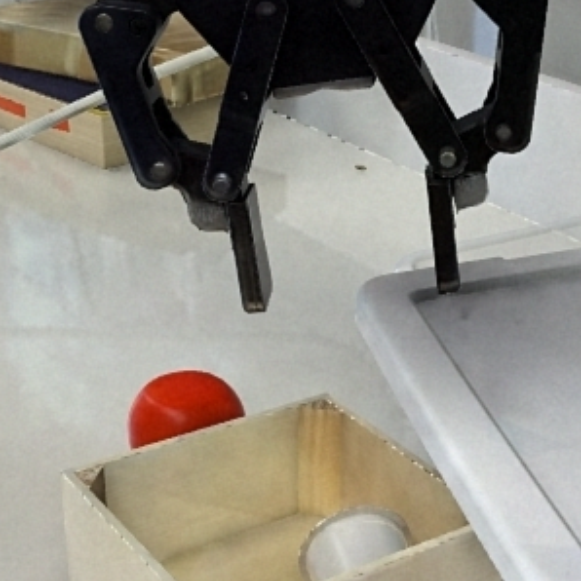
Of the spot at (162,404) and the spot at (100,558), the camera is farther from the spot at (162,404).
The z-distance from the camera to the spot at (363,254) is 985 mm.
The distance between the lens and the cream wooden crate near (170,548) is 627 mm.
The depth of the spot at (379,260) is 974 mm.
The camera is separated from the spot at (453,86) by 1088 mm.
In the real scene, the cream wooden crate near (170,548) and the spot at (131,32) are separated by 284 mm, point to point.
